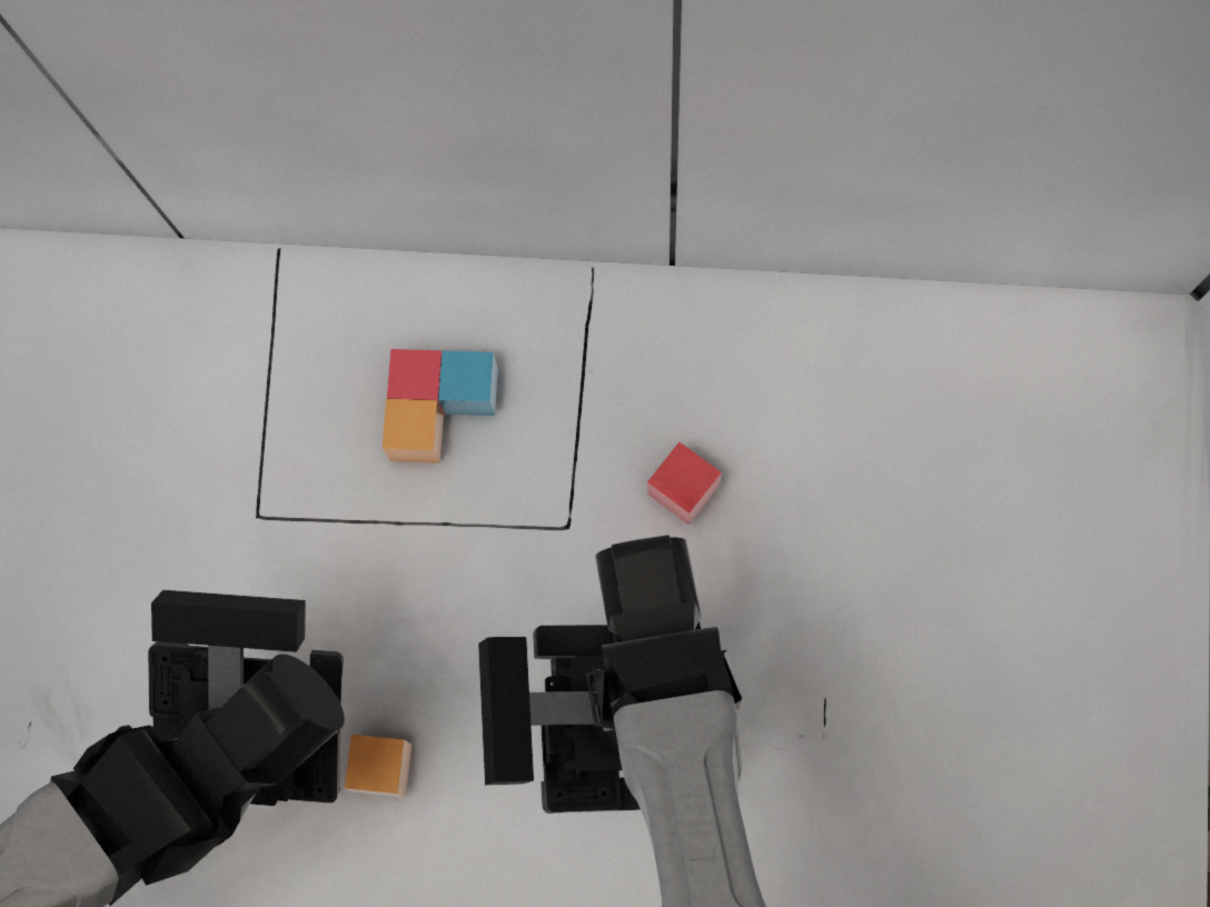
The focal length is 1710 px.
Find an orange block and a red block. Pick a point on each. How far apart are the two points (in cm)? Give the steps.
Orange block: pixel (373, 775), depth ≈ 125.8 cm
Red block: pixel (690, 492), depth ≈ 128.3 cm
Offset in the image plane ≈ 31.4 cm
Depth offset = 128.3 - 125.8 = 2.5 cm
Straight-line distance = sqrt(offset in the image plane^2 + depth offset^2) = sqrt(31.4^2 + 2.5^2) = 31.5 cm
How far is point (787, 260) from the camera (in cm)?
132.9
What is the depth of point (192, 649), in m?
1.10
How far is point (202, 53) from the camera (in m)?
1.04
